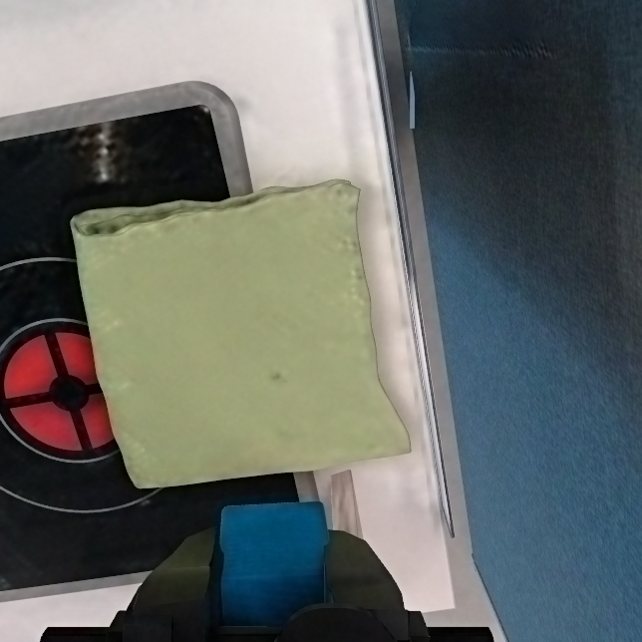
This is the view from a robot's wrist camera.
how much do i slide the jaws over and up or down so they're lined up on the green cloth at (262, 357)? 0.7 cm to the left, 5.4 cm up
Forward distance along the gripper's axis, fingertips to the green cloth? ~4.9 cm
